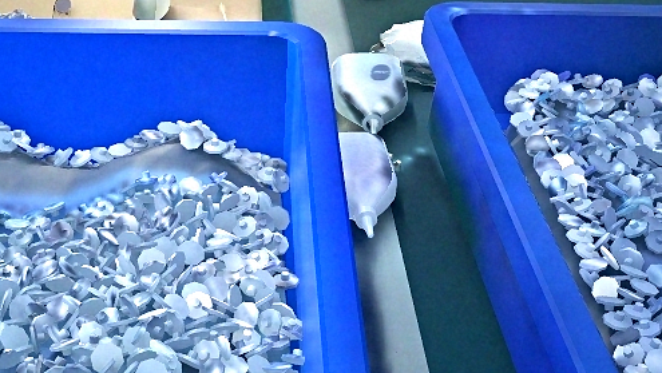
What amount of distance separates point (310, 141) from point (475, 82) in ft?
0.491

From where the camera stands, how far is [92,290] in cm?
50.2

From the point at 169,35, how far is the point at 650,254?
297 mm

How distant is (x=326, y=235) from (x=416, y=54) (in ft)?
1.241

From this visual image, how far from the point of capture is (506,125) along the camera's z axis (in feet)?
2.508

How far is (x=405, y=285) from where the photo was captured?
1.977 ft

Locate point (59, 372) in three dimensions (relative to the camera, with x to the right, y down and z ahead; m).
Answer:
(-0.117, 0.080, 0.454)

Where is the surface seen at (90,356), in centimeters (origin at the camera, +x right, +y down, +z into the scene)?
(-10.5, 7.4, 46.3)

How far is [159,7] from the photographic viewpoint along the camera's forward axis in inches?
33.98

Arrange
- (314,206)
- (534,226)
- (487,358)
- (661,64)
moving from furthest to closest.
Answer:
(661,64), (487,358), (534,226), (314,206)

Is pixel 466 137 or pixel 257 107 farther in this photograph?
pixel 257 107

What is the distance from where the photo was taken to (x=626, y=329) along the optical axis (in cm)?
52.0

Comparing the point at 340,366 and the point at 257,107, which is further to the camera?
the point at 257,107

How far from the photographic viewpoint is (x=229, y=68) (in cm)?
64.0

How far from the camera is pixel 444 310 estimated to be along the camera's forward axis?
58.9 cm

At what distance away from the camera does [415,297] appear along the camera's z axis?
1.959 ft

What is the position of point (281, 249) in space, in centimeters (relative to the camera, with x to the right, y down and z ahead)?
(-2.7, 3.4, 57.8)

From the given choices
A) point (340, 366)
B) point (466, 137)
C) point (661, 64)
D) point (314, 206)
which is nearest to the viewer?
point (340, 366)

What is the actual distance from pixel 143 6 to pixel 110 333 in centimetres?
43.1

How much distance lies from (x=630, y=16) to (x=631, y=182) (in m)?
0.153

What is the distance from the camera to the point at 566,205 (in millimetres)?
596

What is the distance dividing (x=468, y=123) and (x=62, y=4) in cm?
42.4

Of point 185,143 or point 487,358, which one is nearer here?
point 487,358
